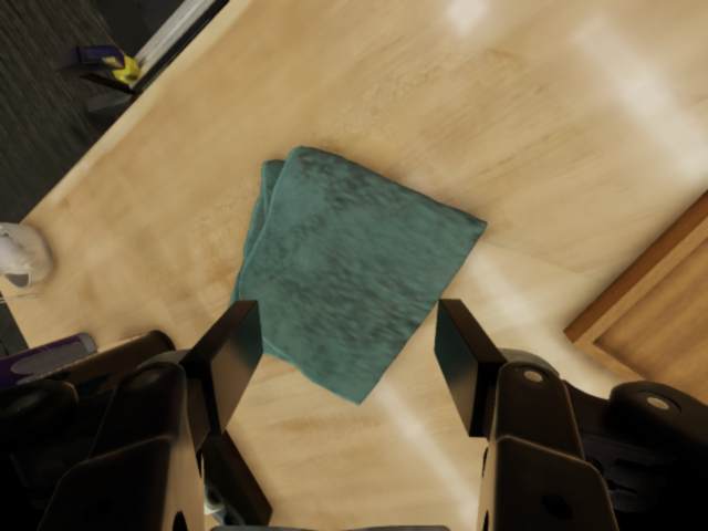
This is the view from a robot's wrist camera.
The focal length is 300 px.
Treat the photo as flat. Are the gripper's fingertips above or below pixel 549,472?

The gripper's fingertips appear above pixel 549,472 in the photo.

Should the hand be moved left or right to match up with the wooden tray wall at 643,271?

The answer is right.

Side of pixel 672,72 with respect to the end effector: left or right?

Pixel 672,72? right.

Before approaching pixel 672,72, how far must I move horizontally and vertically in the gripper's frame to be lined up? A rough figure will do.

Move 8 in right and 4 in up.

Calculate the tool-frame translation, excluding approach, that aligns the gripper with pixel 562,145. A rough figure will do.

The gripper should go 6 in right and 3 in up.

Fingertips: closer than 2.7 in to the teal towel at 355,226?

No.

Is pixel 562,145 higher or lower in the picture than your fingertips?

In the picture, pixel 562,145 appears higher than the fingertips.

